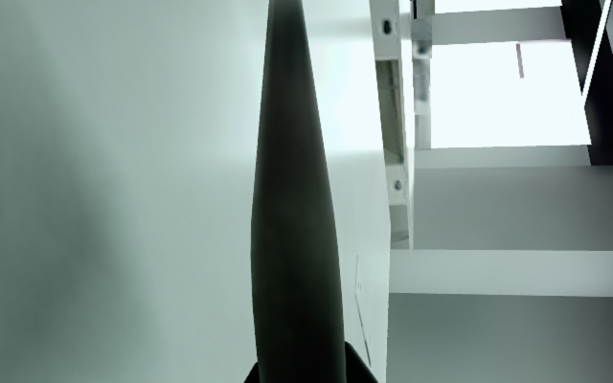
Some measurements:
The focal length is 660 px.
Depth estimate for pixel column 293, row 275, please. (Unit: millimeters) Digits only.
64
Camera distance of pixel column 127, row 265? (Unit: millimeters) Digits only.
259
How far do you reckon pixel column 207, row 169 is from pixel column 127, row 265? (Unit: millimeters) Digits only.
104
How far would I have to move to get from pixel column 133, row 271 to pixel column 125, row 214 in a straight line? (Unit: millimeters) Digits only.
24
